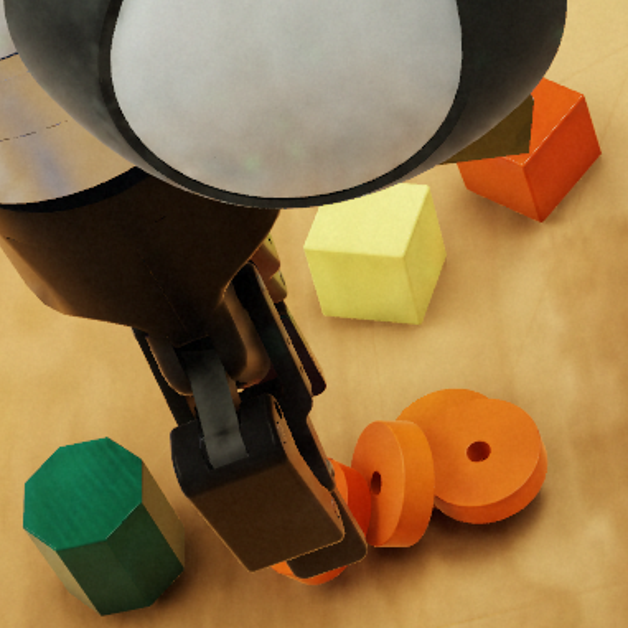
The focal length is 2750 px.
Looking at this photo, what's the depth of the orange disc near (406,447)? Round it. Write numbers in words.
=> Seventy-eight centimetres.
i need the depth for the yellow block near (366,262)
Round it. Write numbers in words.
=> Eighty-four centimetres.
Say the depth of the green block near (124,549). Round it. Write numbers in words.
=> Eighty centimetres.
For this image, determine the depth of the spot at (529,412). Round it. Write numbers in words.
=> Eighty-two centimetres.
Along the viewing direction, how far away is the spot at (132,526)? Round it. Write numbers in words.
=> Eighty centimetres.
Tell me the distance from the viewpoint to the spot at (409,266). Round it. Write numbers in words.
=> Eighty-four centimetres.
